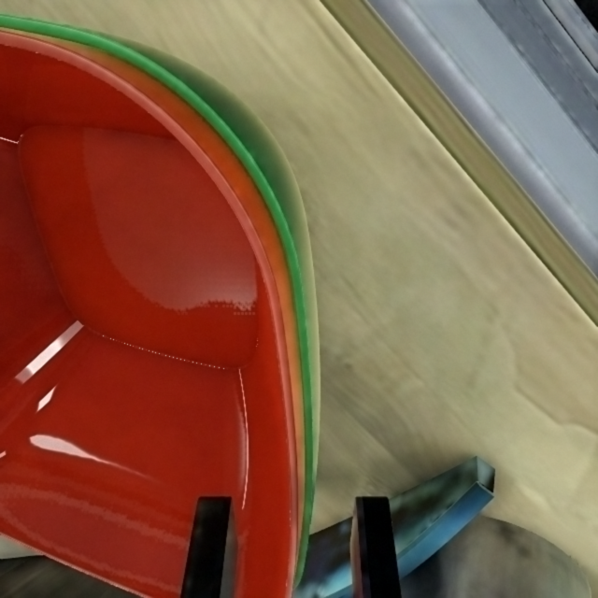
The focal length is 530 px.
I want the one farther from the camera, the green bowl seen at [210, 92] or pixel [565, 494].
pixel [565, 494]

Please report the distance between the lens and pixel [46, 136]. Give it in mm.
196

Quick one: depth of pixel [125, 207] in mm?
201

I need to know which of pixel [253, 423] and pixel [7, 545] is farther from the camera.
pixel [7, 545]

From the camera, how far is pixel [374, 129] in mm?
164

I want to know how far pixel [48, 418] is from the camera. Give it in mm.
244

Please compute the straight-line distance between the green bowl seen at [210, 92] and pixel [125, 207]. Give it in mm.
119

